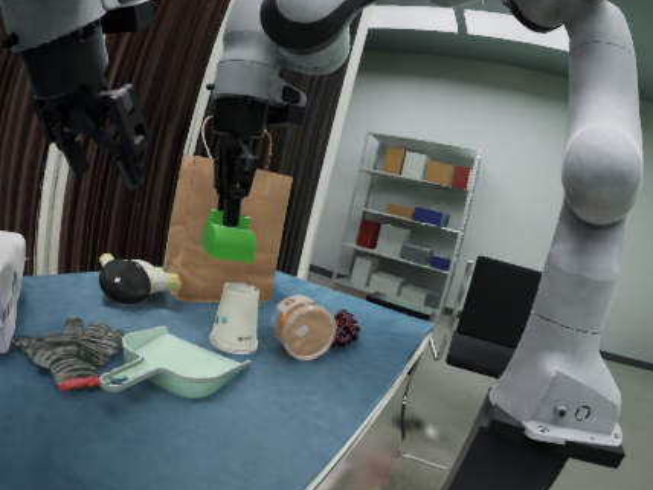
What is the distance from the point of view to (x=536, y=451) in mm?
345

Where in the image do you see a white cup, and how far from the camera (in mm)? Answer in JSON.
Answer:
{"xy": [244, 298], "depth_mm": 462}

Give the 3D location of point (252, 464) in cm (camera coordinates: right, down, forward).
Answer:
(-6.7, 19.5, 26.3)

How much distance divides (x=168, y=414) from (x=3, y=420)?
0.559 ft

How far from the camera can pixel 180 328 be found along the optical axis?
49.4 centimetres

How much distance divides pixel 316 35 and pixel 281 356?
1.391 feet

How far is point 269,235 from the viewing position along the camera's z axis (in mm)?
683

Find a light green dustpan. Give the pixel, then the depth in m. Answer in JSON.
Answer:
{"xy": [164, 356], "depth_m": 0.399}

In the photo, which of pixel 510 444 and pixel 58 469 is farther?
pixel 510 444

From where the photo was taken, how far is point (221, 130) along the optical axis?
16.66 inches

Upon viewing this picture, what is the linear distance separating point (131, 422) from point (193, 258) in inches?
14.45

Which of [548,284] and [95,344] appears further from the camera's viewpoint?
[548,284]

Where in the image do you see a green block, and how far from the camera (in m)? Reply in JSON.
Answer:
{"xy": [241, 243], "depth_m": 0.457}

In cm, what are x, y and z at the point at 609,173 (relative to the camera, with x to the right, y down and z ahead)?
(29.0, -7.3, 27.0)

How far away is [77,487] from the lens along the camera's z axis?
0.168 metres

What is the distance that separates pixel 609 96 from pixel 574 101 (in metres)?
0.055

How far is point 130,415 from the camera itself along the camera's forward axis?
0.274 m

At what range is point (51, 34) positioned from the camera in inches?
6.41

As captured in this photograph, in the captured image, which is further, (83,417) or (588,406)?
(588,406)

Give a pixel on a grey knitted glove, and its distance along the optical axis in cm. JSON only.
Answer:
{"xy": [95, 342], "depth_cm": 35.1}

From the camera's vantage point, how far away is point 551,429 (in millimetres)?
336
